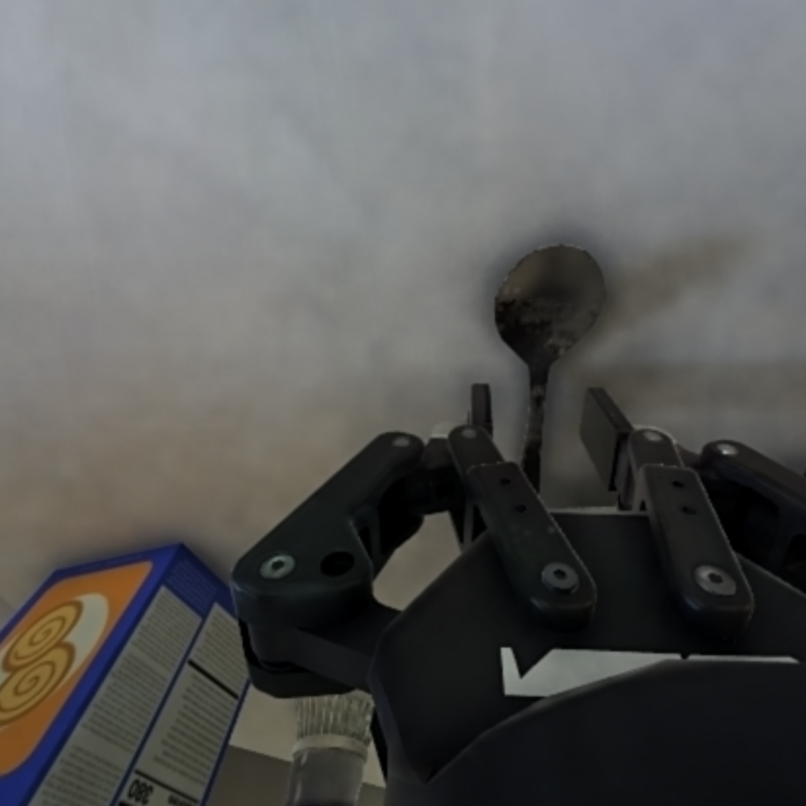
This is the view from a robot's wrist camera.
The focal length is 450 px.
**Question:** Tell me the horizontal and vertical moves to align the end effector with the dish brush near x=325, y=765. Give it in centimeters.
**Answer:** Getting the TCP in line with the dish brush near x=325, y=765 takes 12.5 centimeters left and 29.8 centimeters down.

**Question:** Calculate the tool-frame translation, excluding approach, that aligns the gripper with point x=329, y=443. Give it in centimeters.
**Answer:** The lateral and vertical move bringing the gripper in line with point x=329, y=443 is 8.8 centimeters left and 2.6 centimeters down.

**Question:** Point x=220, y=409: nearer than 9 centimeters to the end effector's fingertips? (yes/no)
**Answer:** no

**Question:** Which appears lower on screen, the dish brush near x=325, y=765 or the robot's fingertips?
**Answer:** In the picture, the dish brush near x=325, y=765 appears lower than the robot's fingertips.

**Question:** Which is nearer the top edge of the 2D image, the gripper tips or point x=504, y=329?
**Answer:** Point x=504, y=329 is nearer the top of the 2D image than the gripper tips.

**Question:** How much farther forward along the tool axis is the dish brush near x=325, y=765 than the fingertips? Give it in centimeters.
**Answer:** Only counting the approach direction, the dish brush near x=325, y=765 is forward of the fingertip plane by 4.5 centimeters.

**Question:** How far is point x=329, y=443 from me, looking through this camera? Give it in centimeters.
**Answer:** Relative to the camera, point x=329, y=443 sits at a depth of 20.6 centimeters.

